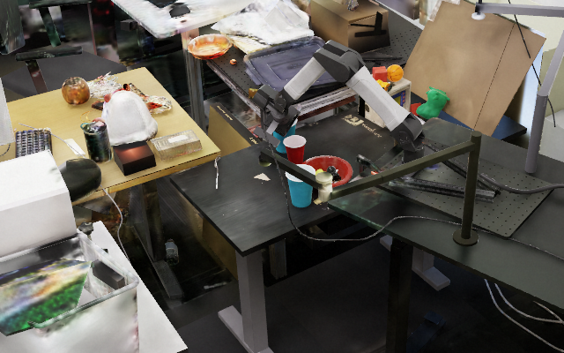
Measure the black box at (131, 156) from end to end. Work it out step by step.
Actual size ~ 13.0 cm
Endpoints: (115, 162), (151, 150)
Size in the image = sqrt((151 - 115)**2 + (162 - 150)**2) = 38 px
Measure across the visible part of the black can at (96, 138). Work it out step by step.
Actual size ~ 15.0 cm
Endpoints: (92, 121), (102, 164)
Size in the image = sqrt((102 - 92)**2 + (164 - 121)**2) = 44 px
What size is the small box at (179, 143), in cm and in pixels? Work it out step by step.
Actual size ~ 15.7 cm
Endpoints: (154, 150), (198, 138)
Size in the image = sqrt((198 - 154)**2 + (150 - 138)**2) = 46 px
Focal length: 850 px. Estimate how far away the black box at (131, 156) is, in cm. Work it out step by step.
Distance = focal length * actual size / size in the image = 850 * 13.0 / 38 = 290.8 cm
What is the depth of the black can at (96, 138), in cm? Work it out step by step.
Distance = focal length * actual size / size in the image = 850 * 15.0 / 44 = 289.8 cm
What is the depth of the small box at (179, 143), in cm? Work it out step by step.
Distance = focal length * actual size / size in the image = 850 * 15.7 / 46 = 290.1 cm
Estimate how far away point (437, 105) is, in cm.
309.8
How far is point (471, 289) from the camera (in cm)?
349.0
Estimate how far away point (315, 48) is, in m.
3.341
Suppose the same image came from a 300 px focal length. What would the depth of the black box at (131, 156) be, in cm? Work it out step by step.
Distance = focal length * actual size / size in the image = 300 * 13.0 / 38 = 102.6 cm
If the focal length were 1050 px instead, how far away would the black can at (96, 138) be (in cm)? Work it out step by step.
Distance = focal length * actual size / size in the image = 1050 * 15.0 / 44 = 358.0 cm
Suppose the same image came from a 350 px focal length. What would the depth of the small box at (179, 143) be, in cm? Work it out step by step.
Distance = focal length * actual size / size in the image = 350 * 15.7 / 46 = 119.5 cm
